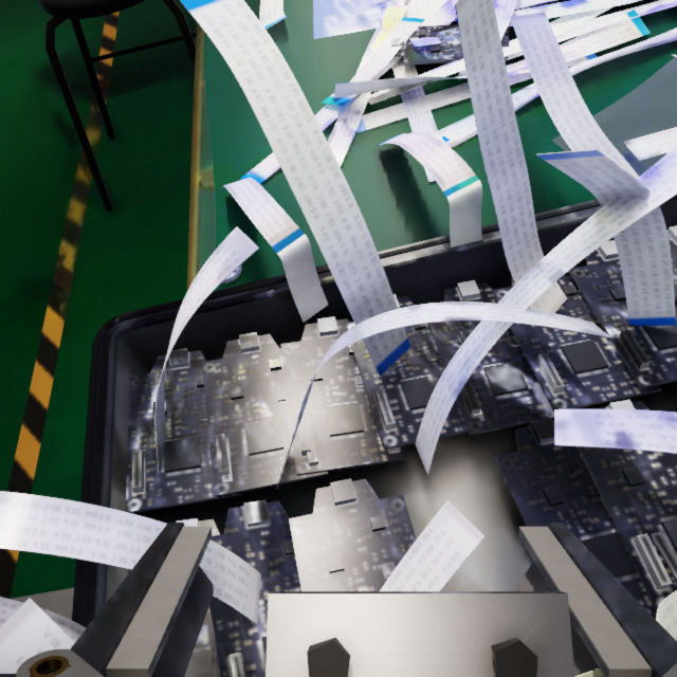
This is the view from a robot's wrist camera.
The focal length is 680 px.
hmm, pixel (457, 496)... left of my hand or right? right
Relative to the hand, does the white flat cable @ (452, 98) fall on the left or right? right
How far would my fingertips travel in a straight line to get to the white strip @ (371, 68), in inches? 12.2 inches
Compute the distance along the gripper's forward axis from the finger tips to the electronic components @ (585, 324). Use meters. 0.015 meters
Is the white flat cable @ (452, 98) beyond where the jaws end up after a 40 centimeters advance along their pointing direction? no
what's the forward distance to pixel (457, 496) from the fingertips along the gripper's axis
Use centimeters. 4.6 centimeters
